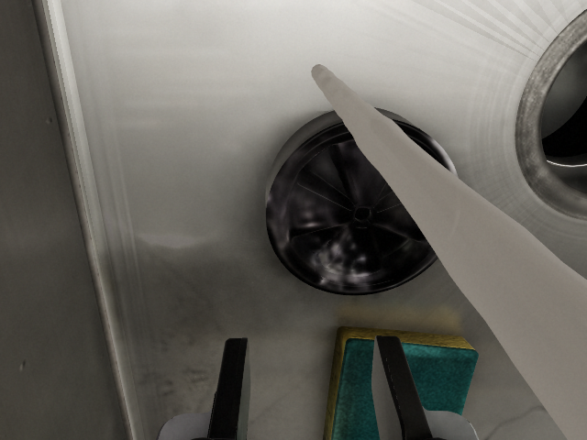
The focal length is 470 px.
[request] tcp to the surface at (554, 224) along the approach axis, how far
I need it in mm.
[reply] 105 millimeters
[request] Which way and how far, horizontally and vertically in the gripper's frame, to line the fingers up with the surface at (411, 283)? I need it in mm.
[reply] right 58 millimeters, down 38 millimeters
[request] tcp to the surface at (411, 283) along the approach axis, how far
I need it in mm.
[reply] 103 millimeters
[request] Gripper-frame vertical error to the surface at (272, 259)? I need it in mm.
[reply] down 21 millimeters
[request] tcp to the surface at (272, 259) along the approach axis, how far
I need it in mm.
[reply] 99 millimeters
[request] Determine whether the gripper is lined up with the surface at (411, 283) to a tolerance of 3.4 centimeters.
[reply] nope
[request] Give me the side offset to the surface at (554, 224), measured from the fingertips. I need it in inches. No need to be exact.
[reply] right 5 inches
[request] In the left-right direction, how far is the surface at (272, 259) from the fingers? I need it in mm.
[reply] left 16 millimeters
